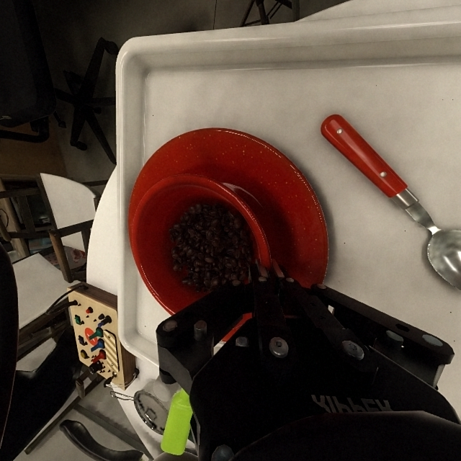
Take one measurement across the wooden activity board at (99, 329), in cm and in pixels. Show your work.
Actual size ≈ 23.5 cm
Edges: (68, 287), (135, 378)
Apparent size = √((135 − 68)² + (378 − 287)²) = 113 px
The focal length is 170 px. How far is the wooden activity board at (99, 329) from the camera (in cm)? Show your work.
Depth = focal length × actual size ÷ apparent size = 170 × 23.5 ÷ 113 = 35.4 cm
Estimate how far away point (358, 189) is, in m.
0.16
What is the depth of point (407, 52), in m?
0.12
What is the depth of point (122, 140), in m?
0.22
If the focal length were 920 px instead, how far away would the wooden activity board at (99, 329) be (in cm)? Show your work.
Depth = focal length × actual size ÷ apparent size = 920 × 23.5 ÷ 113 = 191.3 cm
